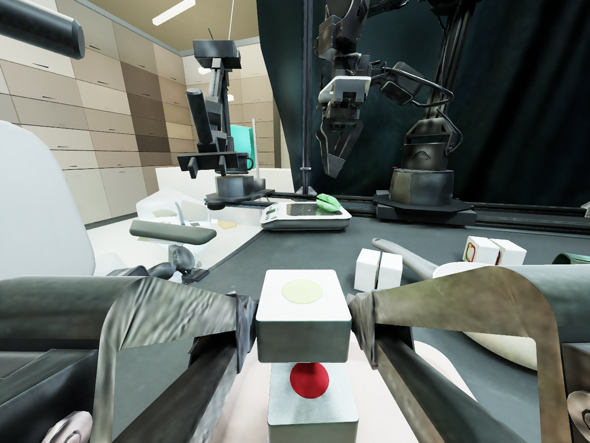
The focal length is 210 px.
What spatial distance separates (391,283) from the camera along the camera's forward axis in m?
0.220

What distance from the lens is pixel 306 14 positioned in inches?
23.39

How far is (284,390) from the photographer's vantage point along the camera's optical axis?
0.315 feet

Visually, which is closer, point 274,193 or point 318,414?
point 318,414

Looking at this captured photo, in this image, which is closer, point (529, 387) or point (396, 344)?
point (396, 344)

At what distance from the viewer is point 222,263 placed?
298 millimetres

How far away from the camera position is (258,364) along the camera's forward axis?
0.152m

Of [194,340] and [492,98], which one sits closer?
[194,340]

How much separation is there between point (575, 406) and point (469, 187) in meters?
0.758

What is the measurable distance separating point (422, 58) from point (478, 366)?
0.778 m

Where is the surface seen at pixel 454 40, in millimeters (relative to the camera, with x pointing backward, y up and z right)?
(-435, 369, 325)

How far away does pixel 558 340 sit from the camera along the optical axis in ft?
0.083

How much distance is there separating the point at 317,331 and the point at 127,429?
0.185 feet

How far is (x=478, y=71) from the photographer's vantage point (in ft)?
1.845

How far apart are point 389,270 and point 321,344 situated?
0.160 m

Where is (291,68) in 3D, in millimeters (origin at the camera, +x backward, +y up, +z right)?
(-685, 489, -11)

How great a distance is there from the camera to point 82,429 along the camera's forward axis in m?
0.022
